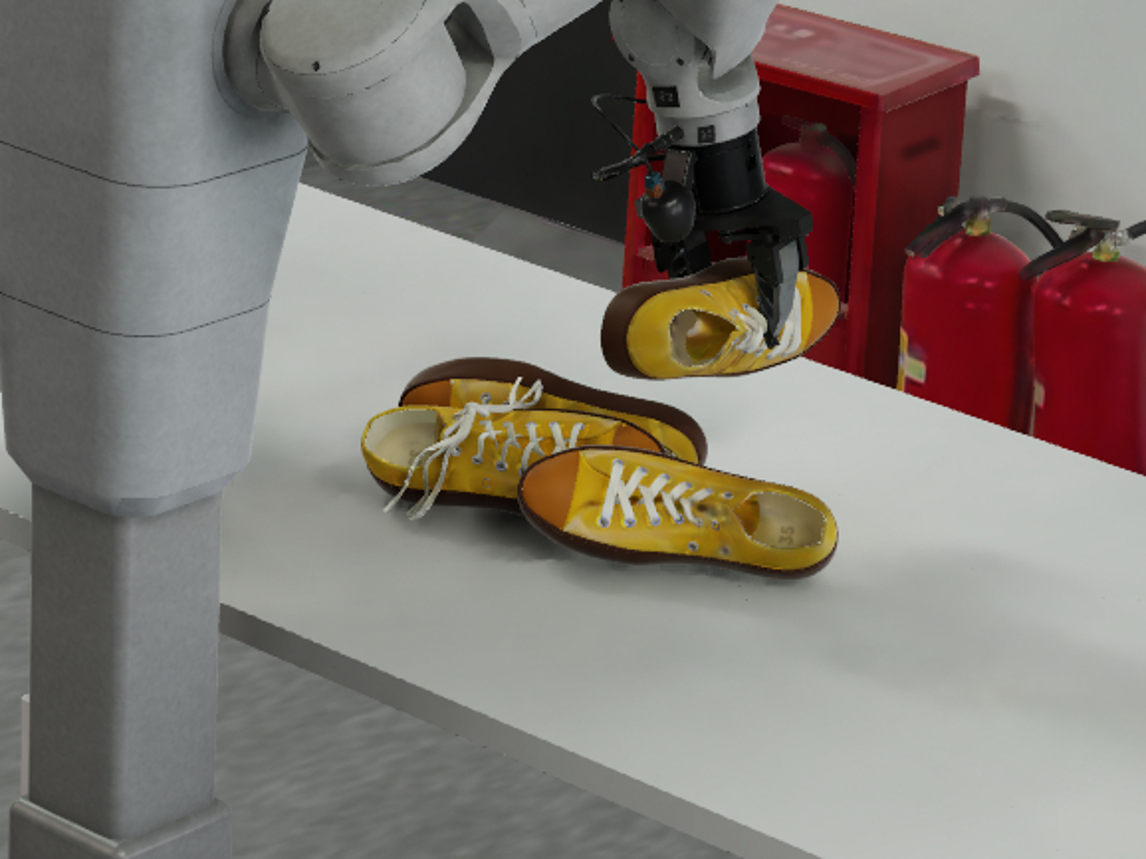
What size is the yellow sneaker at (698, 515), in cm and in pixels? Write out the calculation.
Physical span ≈ 23.8 cm
Endpoints: (517, 489), (838, 535)
Span in pixels = √((838 − 517)² + (535 − 489)²) = 324 px
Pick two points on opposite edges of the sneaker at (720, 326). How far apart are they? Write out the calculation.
Physical span ≈ 8.6 cm
Endpoints: (717, 261), (723, 376)
Span in pixels = √((723 − 717)² + (376 − 261)²) = 115 px
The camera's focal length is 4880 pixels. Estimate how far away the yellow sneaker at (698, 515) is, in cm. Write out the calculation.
Depth = focal length × physical span ÷ span in pixels = 4880 × 23.8 ÷ 324 = 358.5 cm
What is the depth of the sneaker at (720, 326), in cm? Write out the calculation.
Depth = focal length × physical span ÷ span in pixels = 4880 × 8.6 ÷ 115 = 364.9 cm
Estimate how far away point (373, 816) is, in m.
4.880
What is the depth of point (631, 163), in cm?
347.2
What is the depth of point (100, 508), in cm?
330.5
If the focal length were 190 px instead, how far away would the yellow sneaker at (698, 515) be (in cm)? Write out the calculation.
Depth = focal length × physical span ÷ span in pixels = 190 × 23.8 ÷ 324 = 14.0 cm
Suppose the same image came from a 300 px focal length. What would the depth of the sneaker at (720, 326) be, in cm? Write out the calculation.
Depth = focal length × physical span ÷ span in pixels = 300 × 8.6 ÷ 115 = 22.4 cm
